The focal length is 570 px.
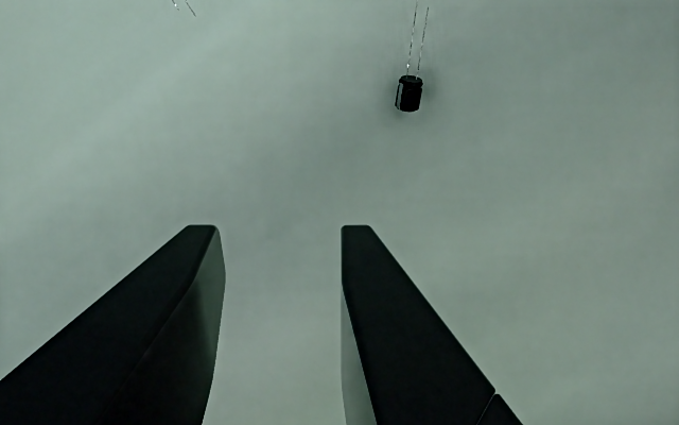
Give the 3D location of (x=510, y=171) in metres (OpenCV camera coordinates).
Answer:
(0.048, -0.011, 0.160)

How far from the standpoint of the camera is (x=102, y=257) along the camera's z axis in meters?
0.181

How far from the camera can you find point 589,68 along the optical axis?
0.472ft

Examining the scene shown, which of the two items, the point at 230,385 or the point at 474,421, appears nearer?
the point at 474,421

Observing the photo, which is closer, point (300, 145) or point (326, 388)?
point (300, 145)

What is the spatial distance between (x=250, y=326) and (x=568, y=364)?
0.112m

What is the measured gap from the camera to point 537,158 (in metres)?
0.158

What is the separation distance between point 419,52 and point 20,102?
0.352 feet

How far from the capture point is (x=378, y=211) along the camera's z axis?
0.169 metres

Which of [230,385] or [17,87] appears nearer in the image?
[17,87]

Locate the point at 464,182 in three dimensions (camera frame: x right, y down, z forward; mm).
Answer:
(36, -9, 162)

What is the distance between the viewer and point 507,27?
139 millimetres

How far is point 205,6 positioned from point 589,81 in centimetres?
9.8

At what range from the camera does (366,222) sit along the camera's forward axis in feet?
0.560

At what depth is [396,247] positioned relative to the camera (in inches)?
6.89

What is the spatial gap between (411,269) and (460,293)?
0.063ft

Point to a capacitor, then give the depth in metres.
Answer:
(414, 87), 0.141 metres

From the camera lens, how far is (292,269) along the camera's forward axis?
0.181 meters
